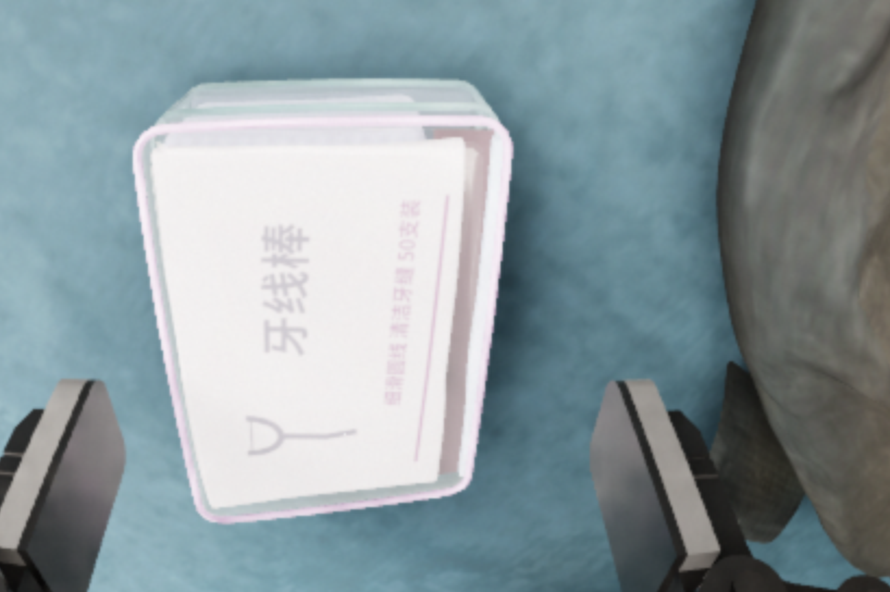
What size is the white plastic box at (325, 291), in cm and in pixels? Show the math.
Physical size ≈ 8.8 cm
Endpoints: (320, 80), (331, 511)
Apparent size = √((331 - 320)² + (511 - 80)²) = 431 px
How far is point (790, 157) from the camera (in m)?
0.11
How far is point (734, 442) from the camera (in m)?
0.18
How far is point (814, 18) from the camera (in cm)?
9.5
